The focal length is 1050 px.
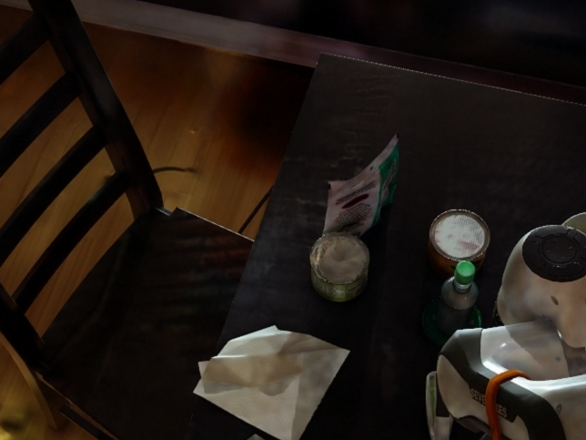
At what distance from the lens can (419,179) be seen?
165.6 centimetres

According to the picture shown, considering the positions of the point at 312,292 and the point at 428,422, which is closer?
the point at 428,422

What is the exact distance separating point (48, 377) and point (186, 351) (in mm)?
244

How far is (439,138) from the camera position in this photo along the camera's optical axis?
169.3cm

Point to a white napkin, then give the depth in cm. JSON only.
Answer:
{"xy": [278, 386], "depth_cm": 147.9}

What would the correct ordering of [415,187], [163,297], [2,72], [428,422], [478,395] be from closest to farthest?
[478,395], [428,422], [2,72], [415,187], [163,297]

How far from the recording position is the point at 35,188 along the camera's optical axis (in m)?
1.700

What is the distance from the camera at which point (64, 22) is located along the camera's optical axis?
5.182 feet

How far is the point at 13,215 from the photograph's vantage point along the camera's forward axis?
1.676 metres

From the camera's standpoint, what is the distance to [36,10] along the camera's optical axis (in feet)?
5.093

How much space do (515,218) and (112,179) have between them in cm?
70.4

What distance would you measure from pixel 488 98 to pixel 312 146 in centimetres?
30.0

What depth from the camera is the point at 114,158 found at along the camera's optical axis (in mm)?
1833

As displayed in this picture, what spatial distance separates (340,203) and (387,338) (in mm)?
213

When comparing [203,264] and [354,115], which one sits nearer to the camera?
[354,115]

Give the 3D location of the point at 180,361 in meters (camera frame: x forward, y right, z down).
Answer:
(1.826, -0.196, 0.246)

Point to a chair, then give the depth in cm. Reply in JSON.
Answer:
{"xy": [99, 357], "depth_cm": 183.3}

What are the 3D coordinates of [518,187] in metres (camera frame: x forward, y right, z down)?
(1.644, 0.349, -0.051)

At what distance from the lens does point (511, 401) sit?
2.903 feet
